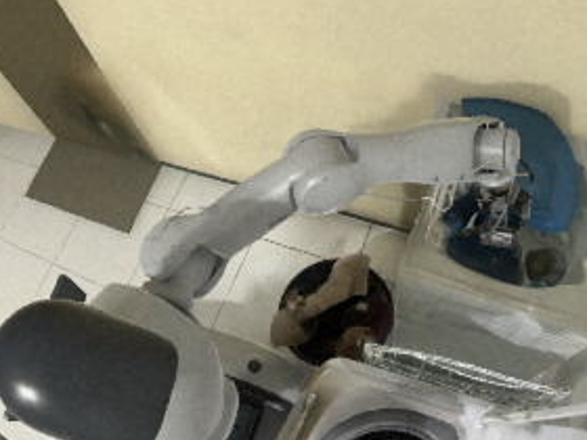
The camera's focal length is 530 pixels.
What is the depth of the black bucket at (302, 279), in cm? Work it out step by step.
Real span ≈ 22.1 cm
Edge pixels: (281, 298), (334, 257)
Span in the image = √((334 − 281)² + (298 − 257)²) = 67 px
Depth = focal length × real span ÷ span in the image = 530 × 22.1 ÷ 67 = 174.8 cm
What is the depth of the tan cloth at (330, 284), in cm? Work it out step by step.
Real span ≈ 28.0 cm
Edge pixels: (287, 303), (368, 269)
Span in the image = √((368 − 287)² + (303 − 269)²) = 88 px
Depth = focal length × real span ÷ span in the image = 530 × 28.0 ÷ 88 = 168.6 cm
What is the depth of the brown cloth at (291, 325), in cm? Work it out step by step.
Real span ≈ 14.1 cm
Edge pixels: (270, 325), (314, 325)
Span in the image = 314 − 270 = 44 px
Depth = focal length × real span ÷ span in the image = 530 × 14.1 ÷ 44 = 169.8 cm
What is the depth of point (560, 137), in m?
1.204
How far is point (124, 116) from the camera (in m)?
2.334
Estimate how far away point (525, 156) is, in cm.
115.2
